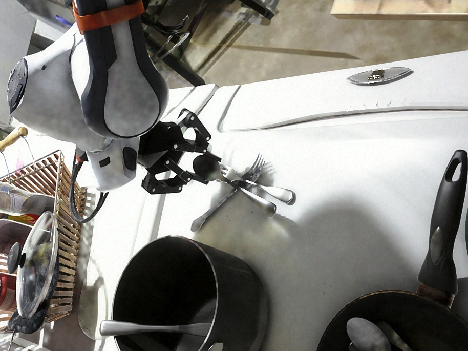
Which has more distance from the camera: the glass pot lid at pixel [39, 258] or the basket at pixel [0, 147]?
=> basket
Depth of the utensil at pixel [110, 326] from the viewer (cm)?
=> 82.8
